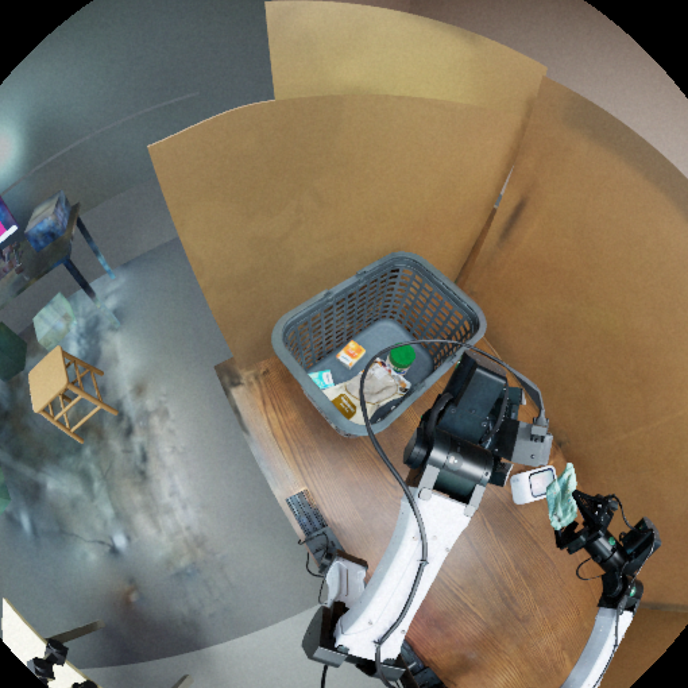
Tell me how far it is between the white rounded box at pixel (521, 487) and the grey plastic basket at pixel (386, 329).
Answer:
About 620 mm, straight-line.
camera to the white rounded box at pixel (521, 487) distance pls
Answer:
I'd estimate 670 mm.
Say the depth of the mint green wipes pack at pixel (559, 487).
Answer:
Somewhere near 433 mm.
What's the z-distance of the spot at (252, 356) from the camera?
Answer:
Maybe 817 mm.
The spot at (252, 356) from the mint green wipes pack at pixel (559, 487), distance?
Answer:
Close to 814 mm.
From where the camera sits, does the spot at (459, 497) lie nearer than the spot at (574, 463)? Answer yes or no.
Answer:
Yes
